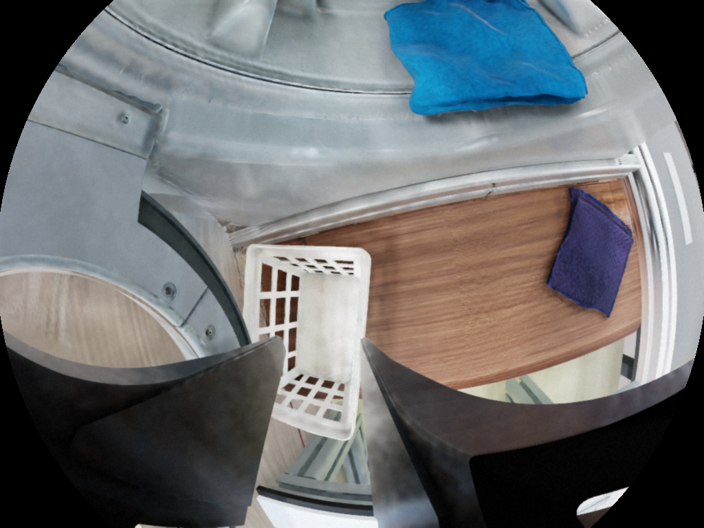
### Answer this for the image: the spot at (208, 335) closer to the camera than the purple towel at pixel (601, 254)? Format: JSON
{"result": true}

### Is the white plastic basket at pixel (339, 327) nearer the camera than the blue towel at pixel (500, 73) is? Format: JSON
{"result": false}

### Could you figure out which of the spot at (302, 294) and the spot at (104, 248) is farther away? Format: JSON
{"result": "spot at (302, 294)"}

